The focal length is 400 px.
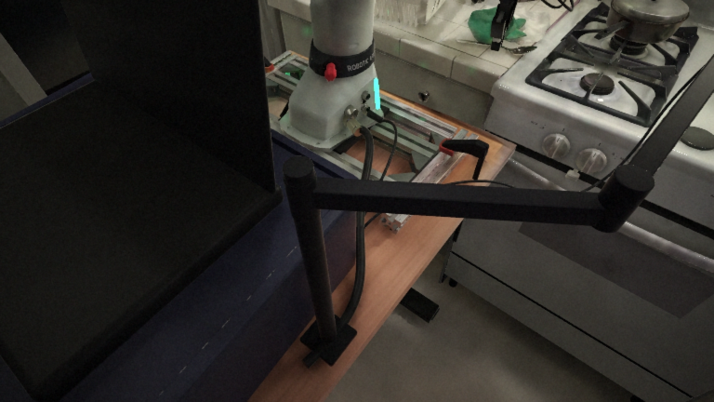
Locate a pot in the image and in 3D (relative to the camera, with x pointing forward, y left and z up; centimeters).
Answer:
(667, 30), at (90.8, -70.2, 38.5)

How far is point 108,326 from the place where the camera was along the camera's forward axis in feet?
1.18

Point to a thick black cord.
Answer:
[362, 256]

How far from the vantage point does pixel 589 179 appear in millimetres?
866

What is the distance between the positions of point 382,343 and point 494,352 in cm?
39.3

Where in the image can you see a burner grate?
(539, 73)

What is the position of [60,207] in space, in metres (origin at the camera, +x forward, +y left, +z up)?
(0.447, 0.329, -0.008)

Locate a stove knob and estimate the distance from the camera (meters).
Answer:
(595,164), 0.819 meters

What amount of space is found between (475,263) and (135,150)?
106.6 centimetres

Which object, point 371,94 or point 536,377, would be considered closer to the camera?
point 371,94

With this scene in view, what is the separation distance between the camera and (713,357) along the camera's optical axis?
927mm

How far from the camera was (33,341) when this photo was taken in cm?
35.3

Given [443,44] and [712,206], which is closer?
[712,206]

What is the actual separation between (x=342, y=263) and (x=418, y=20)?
73.0cm

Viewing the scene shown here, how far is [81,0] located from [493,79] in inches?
30.58

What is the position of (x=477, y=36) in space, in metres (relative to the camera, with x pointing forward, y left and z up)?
(1.005, -0.301, 0.410)

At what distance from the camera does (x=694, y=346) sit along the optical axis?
0.94 metres

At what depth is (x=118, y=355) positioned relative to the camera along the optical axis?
37.9 centimetres

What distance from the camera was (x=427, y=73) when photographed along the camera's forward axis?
1.05 meters

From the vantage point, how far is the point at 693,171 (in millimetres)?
734

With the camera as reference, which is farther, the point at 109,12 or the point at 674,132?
the point at 109,12
